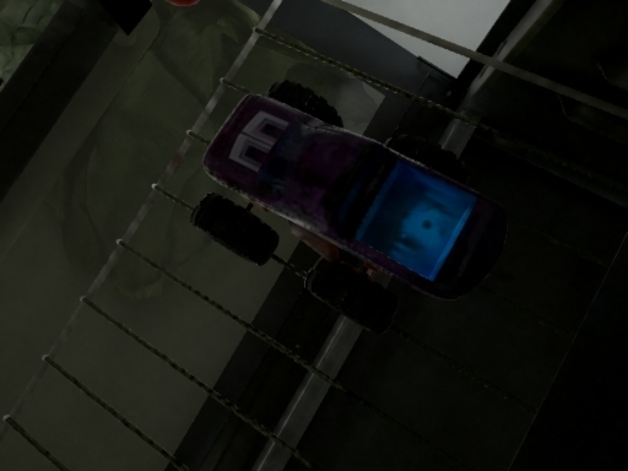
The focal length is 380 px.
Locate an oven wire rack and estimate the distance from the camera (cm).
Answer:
[252,41], 14.6 cm

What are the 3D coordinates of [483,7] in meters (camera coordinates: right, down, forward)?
(0.102, -0.137, 0.226)

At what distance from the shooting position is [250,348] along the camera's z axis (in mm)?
174

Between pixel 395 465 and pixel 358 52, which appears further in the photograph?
pixel 358 52

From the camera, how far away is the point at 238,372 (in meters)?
0.173

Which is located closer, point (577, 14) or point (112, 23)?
point (112, 23)

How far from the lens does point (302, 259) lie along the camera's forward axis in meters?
0.178

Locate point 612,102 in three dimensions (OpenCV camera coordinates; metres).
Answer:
(0.098, -0.044, 0.124)

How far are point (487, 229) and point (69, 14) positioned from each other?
0.650 ft

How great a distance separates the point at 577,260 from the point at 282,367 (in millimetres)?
142

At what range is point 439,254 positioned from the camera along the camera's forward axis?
8.1cm

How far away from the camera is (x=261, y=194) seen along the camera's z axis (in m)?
0.088

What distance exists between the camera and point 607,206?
17.3 cm

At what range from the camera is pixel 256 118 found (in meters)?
0.092

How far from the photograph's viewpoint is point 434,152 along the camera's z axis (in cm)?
9.8

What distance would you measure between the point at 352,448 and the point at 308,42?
0.190 metres

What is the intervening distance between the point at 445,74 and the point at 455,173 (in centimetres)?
11.2

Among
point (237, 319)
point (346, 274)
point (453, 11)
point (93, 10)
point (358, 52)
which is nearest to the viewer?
point (93, 10)

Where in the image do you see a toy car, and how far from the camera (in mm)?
(427, 227), 83 mm
